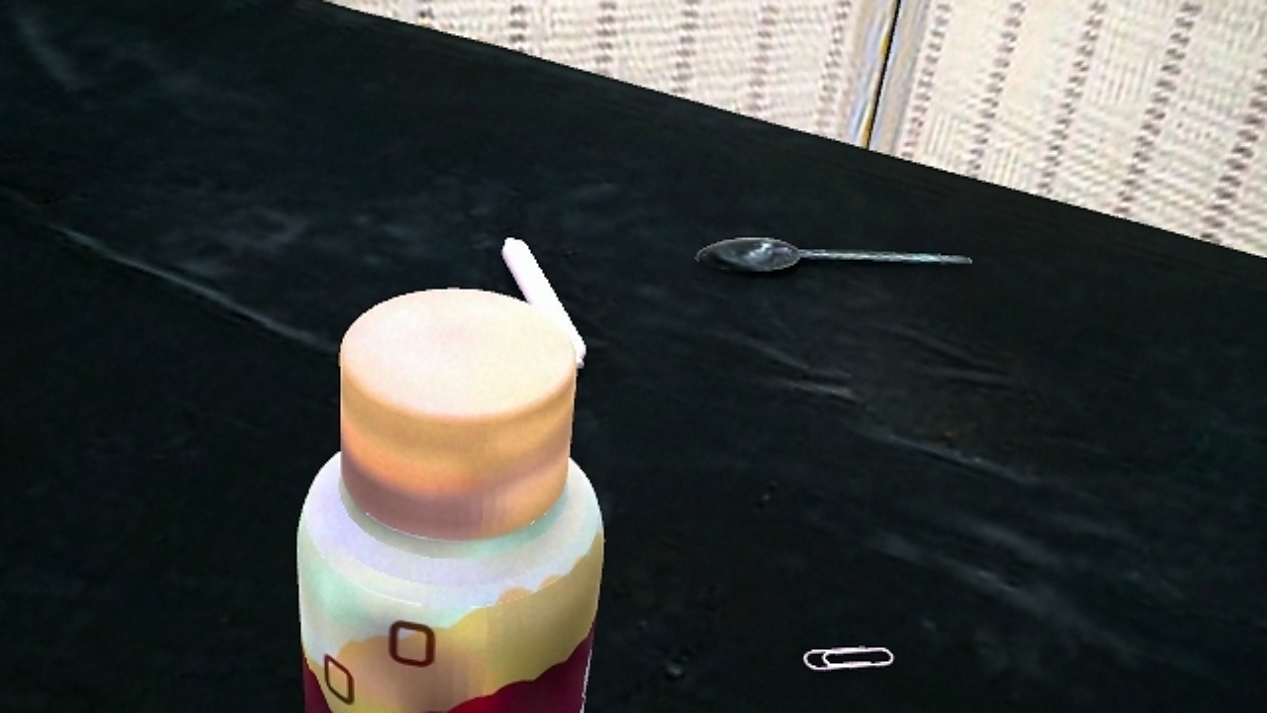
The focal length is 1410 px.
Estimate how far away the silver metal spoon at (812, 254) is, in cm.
65.3
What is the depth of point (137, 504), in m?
0.453
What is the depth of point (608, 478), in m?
0.486
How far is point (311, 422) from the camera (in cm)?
49.7
